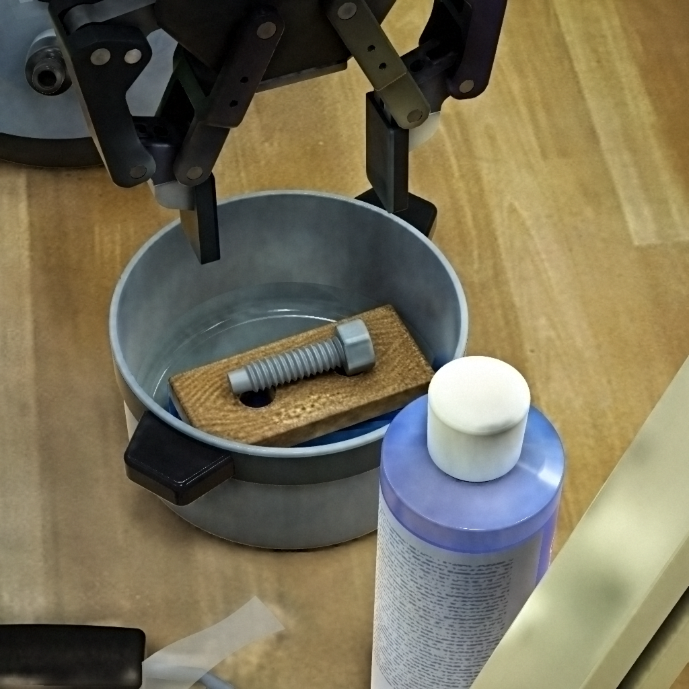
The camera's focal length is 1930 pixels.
Prompt: Distance between the grey bolt at x=353, y=356 and pixel x=491, y=59 please
Response: about 12.7 cm

Prompt: Could you tell me how far apart pixel x=144, y=229 and pixel x=565, y=150 really are?
Response: about 18.1 cm

Prompt: Depth of the grey bolt at x=353, y=356 from the viewer?
Response: about 68.6 cm

Prompt: Which would the camera see as farther away: pixel x=376, y=682 or pixel x=565, y=150?
Response: pixel x=565, y=150

Prompt: Compared with pixel x=568, y=316, is pixel x=528, y=403 farther from the camera?
Response: no

